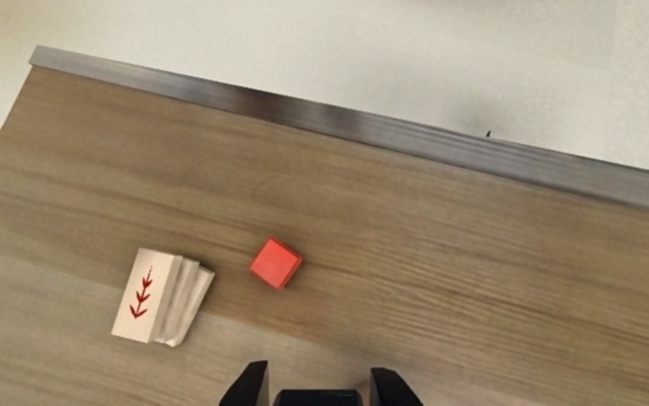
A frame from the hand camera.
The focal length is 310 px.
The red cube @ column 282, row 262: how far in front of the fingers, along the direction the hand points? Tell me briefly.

7.2cm more.

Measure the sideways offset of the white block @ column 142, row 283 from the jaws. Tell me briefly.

From here, 12.8cm left.

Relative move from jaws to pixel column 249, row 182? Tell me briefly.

Roughly 6.5cm left, 11.2cm up and 11.6cm forward.

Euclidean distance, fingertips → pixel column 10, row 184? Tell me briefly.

About 32.7cm straight-line.

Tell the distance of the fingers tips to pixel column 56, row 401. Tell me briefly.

Something like 23.4cm.

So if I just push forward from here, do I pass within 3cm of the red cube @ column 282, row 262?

No.

